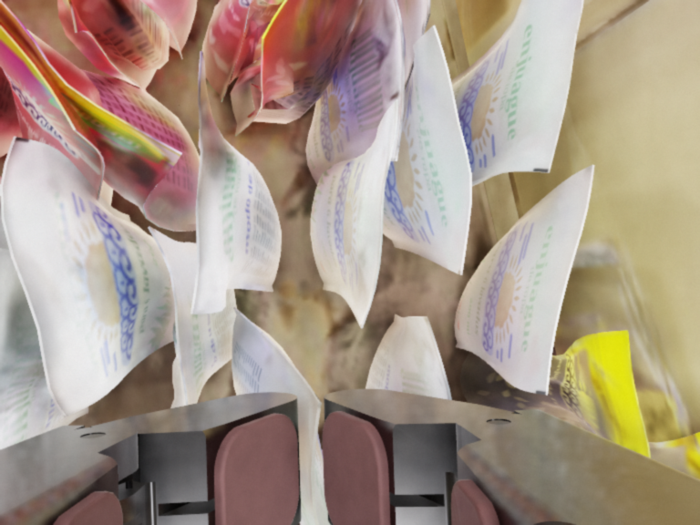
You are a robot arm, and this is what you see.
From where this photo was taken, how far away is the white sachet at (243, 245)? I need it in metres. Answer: Approximately 0.300 metres.
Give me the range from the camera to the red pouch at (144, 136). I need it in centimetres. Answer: Its depth is about 23.1 centimetres.
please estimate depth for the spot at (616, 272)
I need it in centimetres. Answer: 35.6 centimetres, roughly.
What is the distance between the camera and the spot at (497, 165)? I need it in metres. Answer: It's about 0.318 metres away.
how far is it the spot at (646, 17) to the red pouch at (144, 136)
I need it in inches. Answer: Around 8.7 inches, point to point.
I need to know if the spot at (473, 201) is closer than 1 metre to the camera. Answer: yes
